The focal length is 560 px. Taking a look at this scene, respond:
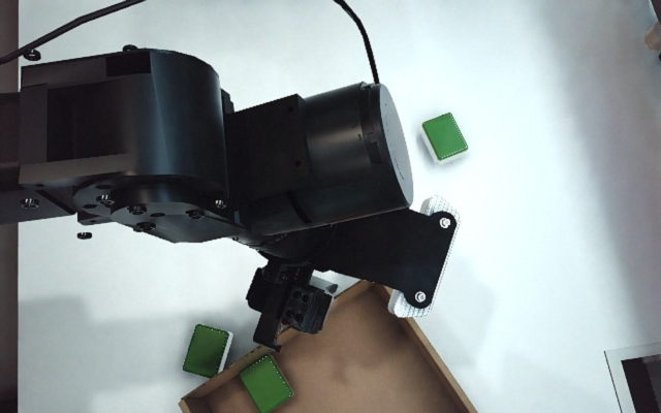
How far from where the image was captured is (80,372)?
53.7 cm

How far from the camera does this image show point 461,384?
1.708ft

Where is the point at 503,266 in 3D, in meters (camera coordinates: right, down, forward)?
(0.169, 0.059, 0.549)

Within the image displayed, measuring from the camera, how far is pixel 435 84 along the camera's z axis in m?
0.605

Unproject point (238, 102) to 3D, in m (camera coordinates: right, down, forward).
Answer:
(-0.100, -0.112, 0.608)

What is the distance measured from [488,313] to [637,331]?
0.455ft

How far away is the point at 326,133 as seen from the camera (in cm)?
24.5

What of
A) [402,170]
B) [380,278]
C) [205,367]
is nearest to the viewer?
[402,170]

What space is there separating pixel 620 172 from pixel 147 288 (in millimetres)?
489

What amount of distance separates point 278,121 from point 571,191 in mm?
415

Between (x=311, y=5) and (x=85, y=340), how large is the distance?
42.8 cm

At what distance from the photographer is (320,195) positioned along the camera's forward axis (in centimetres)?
25.2

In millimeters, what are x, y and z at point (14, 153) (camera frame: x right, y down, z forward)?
(-113, -19, 202)

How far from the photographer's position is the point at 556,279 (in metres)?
0.543

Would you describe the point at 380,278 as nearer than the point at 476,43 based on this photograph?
Yes

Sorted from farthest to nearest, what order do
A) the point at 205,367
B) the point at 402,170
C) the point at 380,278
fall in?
the point at 205,367
the point at 380,278
the point at 402,170

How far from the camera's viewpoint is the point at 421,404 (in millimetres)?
515

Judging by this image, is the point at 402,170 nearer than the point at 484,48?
Yes

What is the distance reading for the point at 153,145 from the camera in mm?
201

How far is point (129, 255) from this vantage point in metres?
0.567

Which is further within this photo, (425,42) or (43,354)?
(425,42)

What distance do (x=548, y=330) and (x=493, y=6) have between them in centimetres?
35.5

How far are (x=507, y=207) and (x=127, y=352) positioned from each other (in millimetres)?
399
